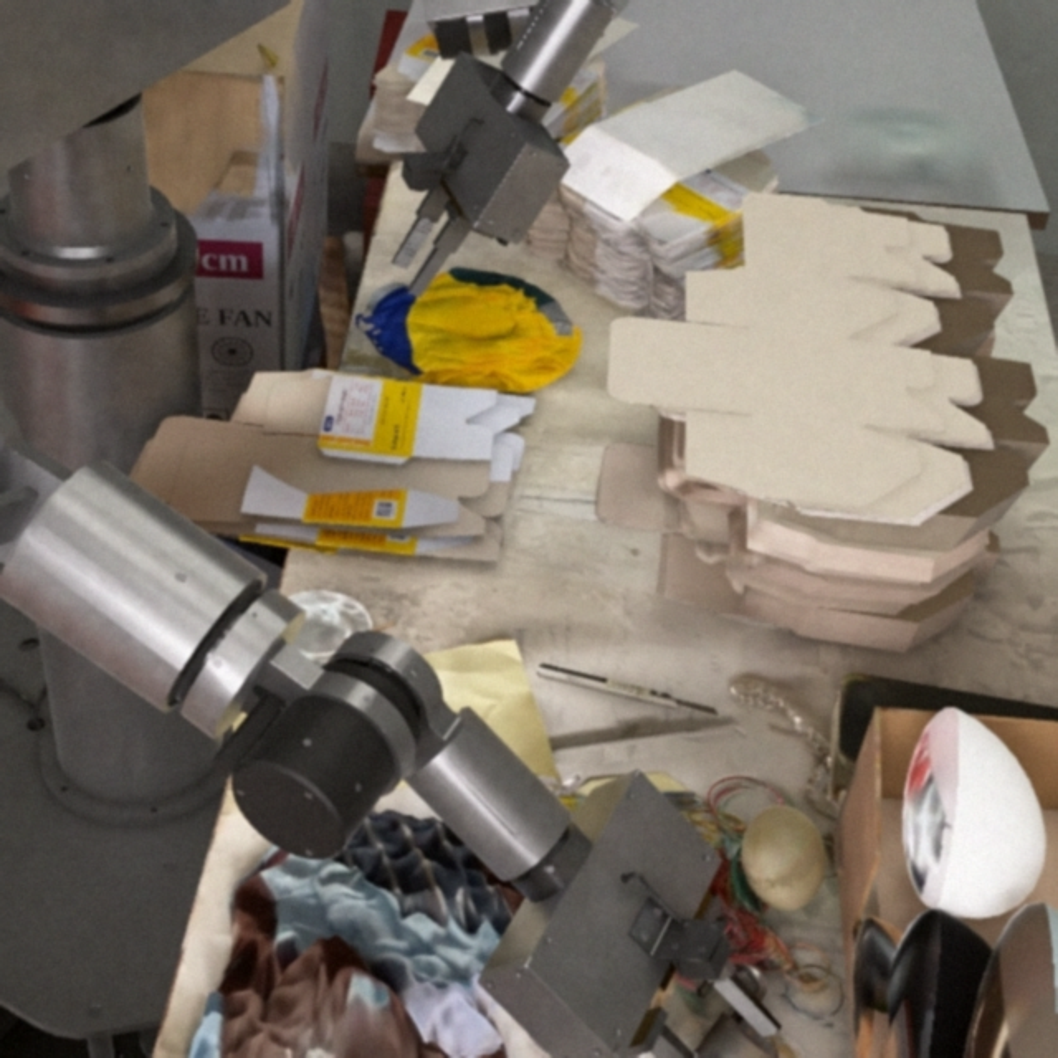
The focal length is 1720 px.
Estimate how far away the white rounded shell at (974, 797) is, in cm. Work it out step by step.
Real size ~ 10.9 cm
Endpoints: (974, 719), (974, 917)
Size in the image = 917 - 719 = 198 px
Depth = focal length * real size / size in the image = 1720 * 10.9 / 198 = 94.7 cm
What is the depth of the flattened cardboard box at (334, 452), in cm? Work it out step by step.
Real size ~ 23.2 cm
Endpoints: (188, 441), (490, 464)
Size in the image = sqrt((490 - 188)**2 + (464 - 441)**2) = 303 px
Depth = focal length * real size / size in the image = 1720 * 23.2 / 303 = 131.7 cm
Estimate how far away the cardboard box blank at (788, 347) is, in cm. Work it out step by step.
Real size ~ 23.2 cm
Endpoints: (610, 329), (932, 362)
Size in the image = sqrt((932 - 610)**2 + (362 - 329)**2) = 324 px
Depth = focal length * real size / size in the image = 1720 * 23.2 / 324 = 123.2 cm
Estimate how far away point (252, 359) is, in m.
1.86
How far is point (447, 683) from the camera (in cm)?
116.6
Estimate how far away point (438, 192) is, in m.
1.33
